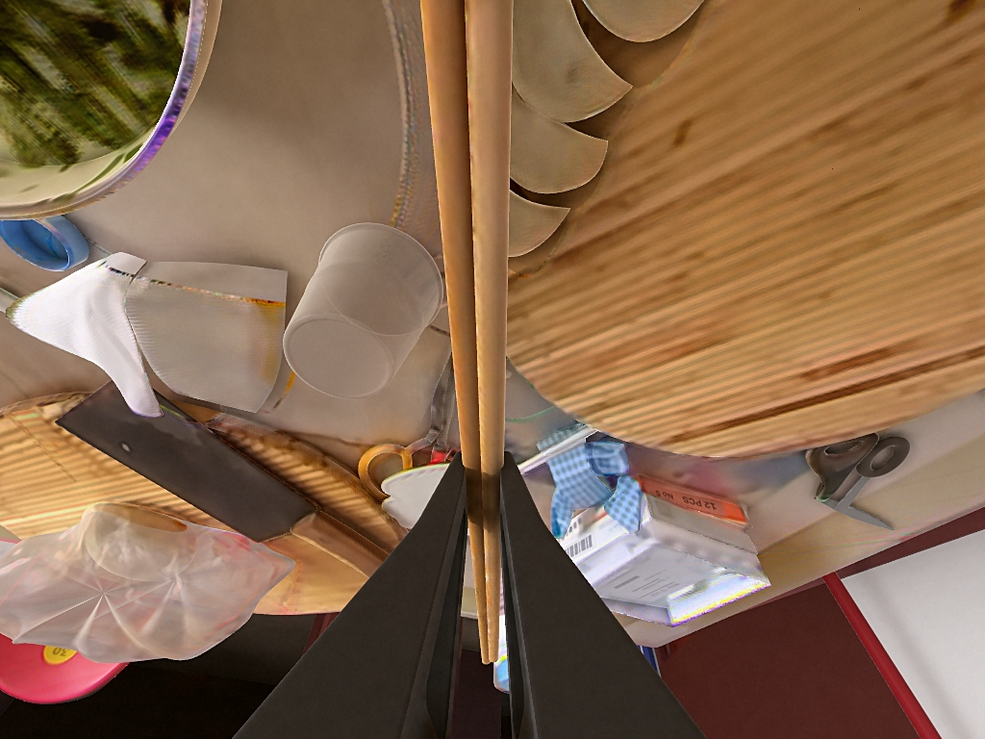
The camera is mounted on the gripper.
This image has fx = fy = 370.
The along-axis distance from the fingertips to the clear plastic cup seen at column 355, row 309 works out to 6.7 centimeters.
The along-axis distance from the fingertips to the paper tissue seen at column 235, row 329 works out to 11.7 centimeters.
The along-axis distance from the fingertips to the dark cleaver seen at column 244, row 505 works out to 12.9 centimeters.
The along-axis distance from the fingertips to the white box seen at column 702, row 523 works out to 10.9 centimeters.
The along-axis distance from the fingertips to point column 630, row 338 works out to 11.3 centimeters.
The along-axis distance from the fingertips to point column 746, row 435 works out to 10.7 centimeters.
